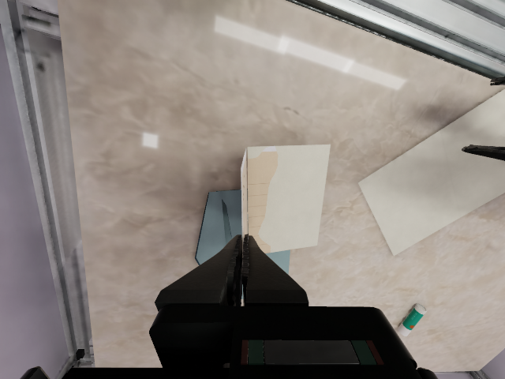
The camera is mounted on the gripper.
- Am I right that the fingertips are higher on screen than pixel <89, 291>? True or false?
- True
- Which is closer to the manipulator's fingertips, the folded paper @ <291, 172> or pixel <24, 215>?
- The folded paper @ <291, 172>
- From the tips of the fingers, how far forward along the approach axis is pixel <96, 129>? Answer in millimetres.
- 115 millimeters
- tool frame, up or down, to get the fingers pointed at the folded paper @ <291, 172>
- Up
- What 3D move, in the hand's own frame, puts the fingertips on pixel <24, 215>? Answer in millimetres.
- 328 millimeters left, 52 millimeters down, 130 millimeters forward
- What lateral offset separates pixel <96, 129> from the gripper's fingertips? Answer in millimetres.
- 172 millimeters left
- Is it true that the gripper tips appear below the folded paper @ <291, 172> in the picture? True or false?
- True
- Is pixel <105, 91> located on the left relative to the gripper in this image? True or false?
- True
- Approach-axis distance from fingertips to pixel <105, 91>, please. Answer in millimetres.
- 116 millimeters
